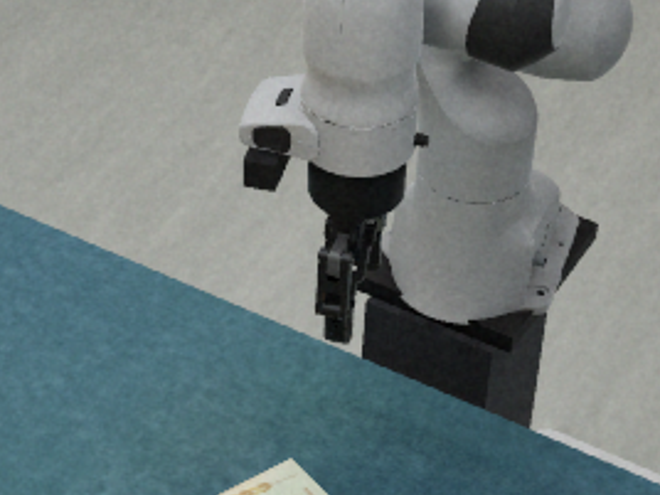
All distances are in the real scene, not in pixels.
spatial distance point (286, 97) to point (264, 185) - 0.07 metres
farther-by point (144, 102) vs point (264, 185) - 1.99 metres
point (444, 378) depth estimate - 2.22 metres
